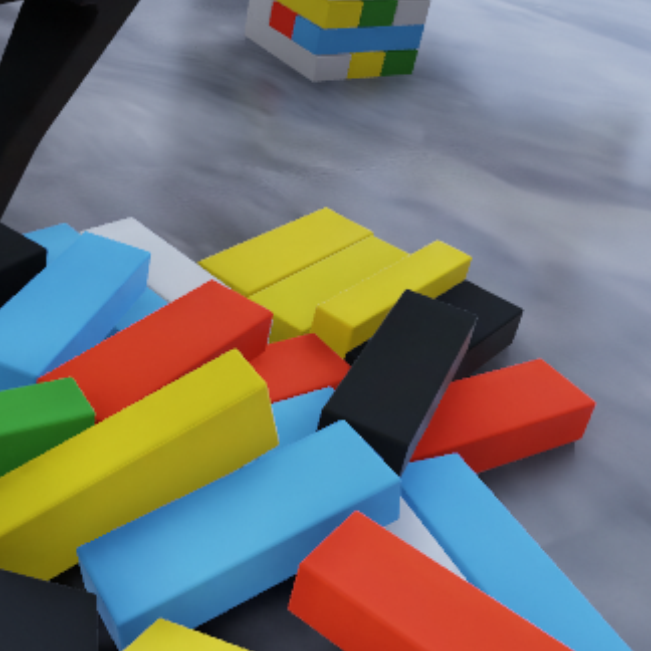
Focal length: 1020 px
Q1. Can you measure the spot at 139,280 to the red block at 364,597, in inches?
A1. 3.6 inches

Q2. Which is farther away in this picture, the spot at 139,280 or the spot at 495,603?
A2. the spot at 139,280

Q3. Tell me how far into the scene the spot at 386,535 sits, measured from the camera. I need it in inches.
A3. 6.4 inches

Q4. Find the distance between the spot at 352,61 and the camera. I need it in inches.
A4. 15.3 inches

Q5. How far is the red block at 364,597 from where the picture was taken, in inches?
A5. 6.0 inches

Q6. Could you tell me how far apart the spot at 352,61 and the spot at 579,400 really are, in inches?
A6. 8.1 inches

Q7. Camera-to-spot at 579,400 range, in inches?
A7. 8.8 inches

